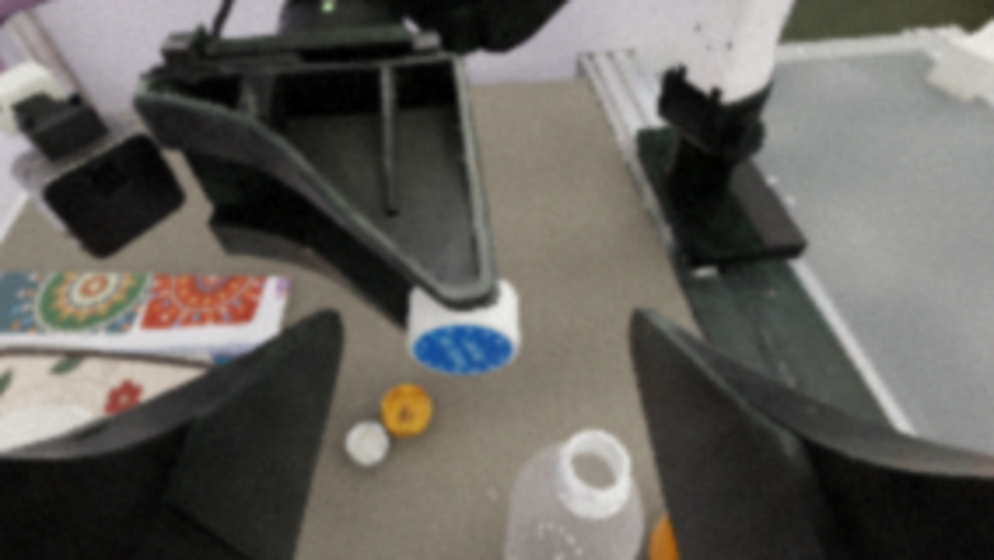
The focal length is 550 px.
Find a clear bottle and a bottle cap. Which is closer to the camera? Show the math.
Clear bottle: at (593, 547), depth ≈ 23.6 cm
Bottle cap: at (439, 334), depth ≈ 13.8 cm
Depths: 13.8 < 23.6
Answer: bottle cap
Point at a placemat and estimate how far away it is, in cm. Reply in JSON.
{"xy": [208, 302], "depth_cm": 53.3}
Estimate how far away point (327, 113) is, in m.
0.179
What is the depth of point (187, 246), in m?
0.589
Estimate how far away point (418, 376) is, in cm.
48.1
